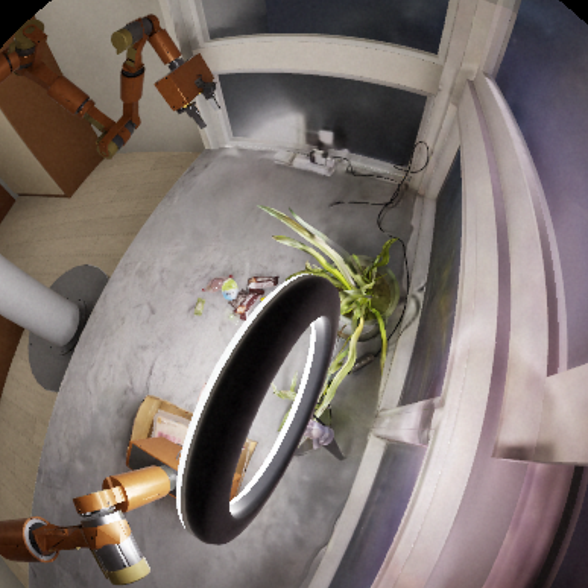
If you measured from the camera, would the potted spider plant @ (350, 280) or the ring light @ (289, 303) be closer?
the ring light
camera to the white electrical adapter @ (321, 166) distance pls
859 mm
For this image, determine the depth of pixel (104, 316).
705 mm
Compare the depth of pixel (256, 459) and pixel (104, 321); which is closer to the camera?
pixel (256, 459)
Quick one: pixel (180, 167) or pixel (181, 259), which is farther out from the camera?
pixel (180, 167)
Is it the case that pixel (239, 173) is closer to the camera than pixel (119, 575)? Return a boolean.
false
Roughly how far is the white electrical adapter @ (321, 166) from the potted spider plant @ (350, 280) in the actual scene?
549 mm
